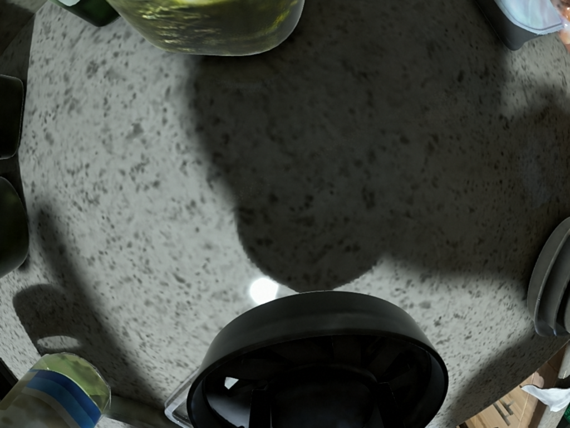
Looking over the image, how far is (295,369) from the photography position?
0.275 ft

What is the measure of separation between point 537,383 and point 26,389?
0.903m

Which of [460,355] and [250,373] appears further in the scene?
[460,355]

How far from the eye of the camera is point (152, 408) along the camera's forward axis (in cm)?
20.8

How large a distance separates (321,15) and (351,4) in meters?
0.022

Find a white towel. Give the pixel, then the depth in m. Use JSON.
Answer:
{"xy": [536, 392], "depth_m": 0.319}

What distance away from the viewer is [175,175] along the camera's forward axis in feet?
0.515

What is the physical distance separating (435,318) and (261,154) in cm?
18.0

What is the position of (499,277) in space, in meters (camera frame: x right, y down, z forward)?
(0.181, 0.054, 0.181)

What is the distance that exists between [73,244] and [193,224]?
10.6 centimetres

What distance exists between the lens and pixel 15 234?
0.144 meters

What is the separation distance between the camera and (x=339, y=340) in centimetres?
8.3

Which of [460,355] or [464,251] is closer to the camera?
[464,251]

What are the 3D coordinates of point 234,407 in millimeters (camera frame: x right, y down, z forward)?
(-20, 77, 91)

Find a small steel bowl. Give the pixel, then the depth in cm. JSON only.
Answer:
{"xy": [549, 252], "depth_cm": 16.1}

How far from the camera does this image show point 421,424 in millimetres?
83

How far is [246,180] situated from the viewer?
159 millimetres

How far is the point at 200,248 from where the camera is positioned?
0.168 meters

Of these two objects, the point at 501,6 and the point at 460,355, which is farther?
the point at 460,355
